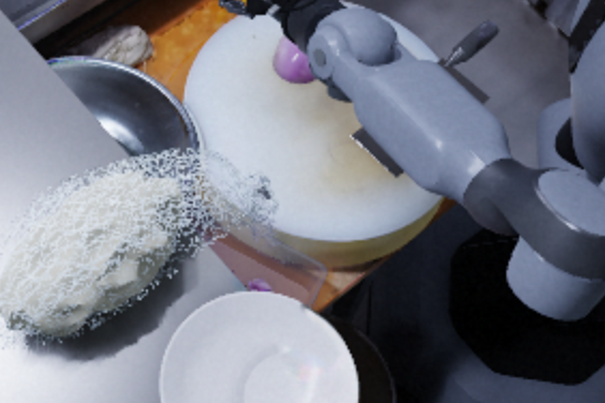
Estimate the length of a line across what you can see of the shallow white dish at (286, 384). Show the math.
Actual size ≈ 19.6 cm
Edge pixels: (159, 384), (358, 384)
Size in the image = 358 − 159 = 199 px
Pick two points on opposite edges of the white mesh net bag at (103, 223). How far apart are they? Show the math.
Actual size ≈ 13.5 cm
Edge pixels: (80, 178), (139, 291)
Size in the image = √((139 − 80)² + (291 − 178)²) = 127 px
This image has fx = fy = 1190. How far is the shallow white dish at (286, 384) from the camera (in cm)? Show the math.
Distance from the camera = focal length × actual size ÷ size in the image = 1190 × 19.6 ÷ 199 = 117.2 cm
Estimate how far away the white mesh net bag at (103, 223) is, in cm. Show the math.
Distance from the camera = focal length × actual size ÷ size in the image = 1190 × 13.5 ÷ 127 = 126.5 cm
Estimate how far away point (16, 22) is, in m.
1.809
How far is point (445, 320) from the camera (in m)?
2.210
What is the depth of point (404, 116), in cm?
124.1
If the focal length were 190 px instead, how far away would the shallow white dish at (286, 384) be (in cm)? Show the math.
Distance from the camera = focal length × actual size ÷ size in the image = 190 × 19.6 ÷ 199 = 18.7 cm
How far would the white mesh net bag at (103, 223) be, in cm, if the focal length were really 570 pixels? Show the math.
Distance from the camera = focal length × actual size ÷ size in the image = 570 × 13.5 ÷ 127 = 60.6 cm
